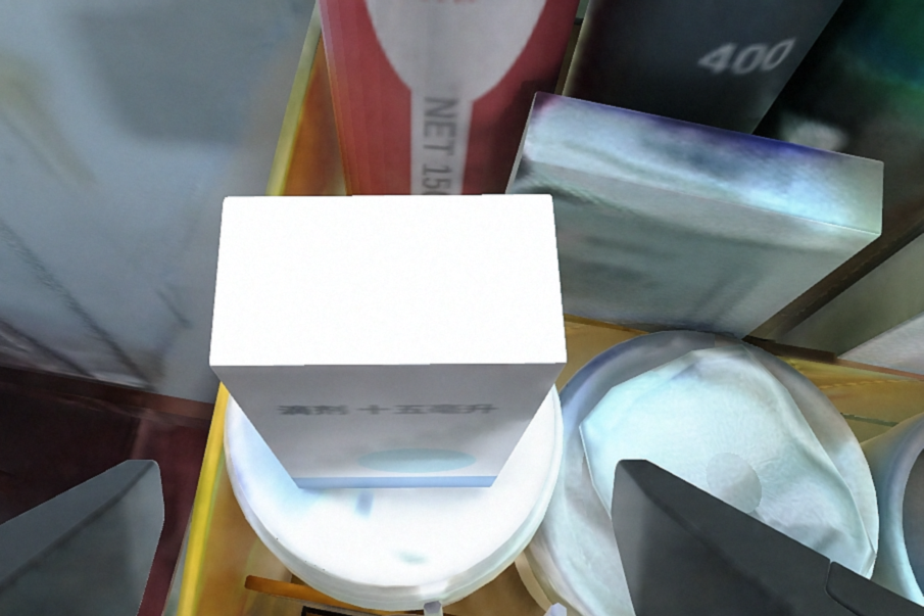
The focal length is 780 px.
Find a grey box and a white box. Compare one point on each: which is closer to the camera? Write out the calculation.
Grey box: pixel (647, 186), depth ≈ 16.5 cm
White box: pixel (418, 394), depth ≈ 10.6 cm
Compare the depths: 10.6 < 16.5
Answer: white box
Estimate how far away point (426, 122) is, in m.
0.191
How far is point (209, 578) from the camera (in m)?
0.203
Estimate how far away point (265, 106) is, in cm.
33.8
